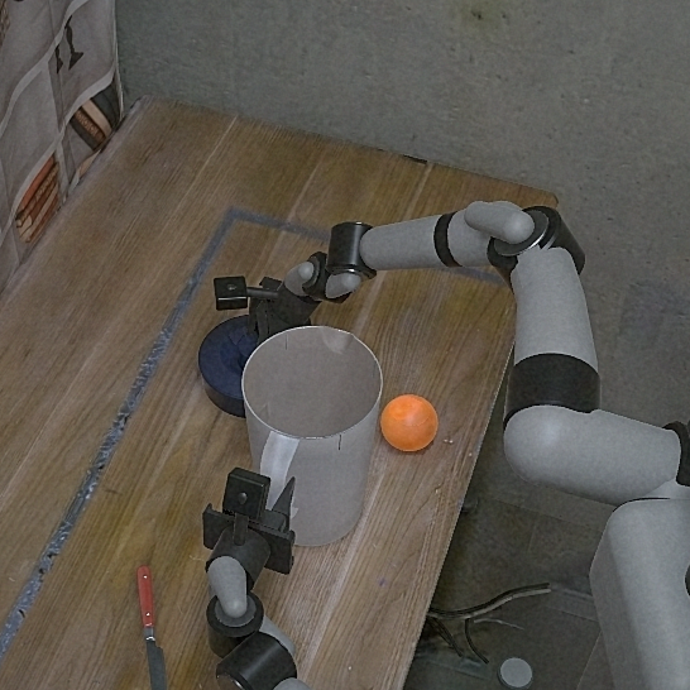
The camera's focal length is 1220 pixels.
Checking: how far is the orange at (x=416, y=413) from my camera right now? No need to be exact. 1.6 meters
I need to know: is the point at (x=509, y=230) nearer the camera than the point at (x=242, y=454) is? Reply YES or NO. YES
How far off is the point at (x=509, y=230) from the table knife at (x=147, y=597)? No need to be exact. 0.6 meters
How far away from the viewer does the point at (x=312, y=105) sit? No need to be exact. 2.0 meters
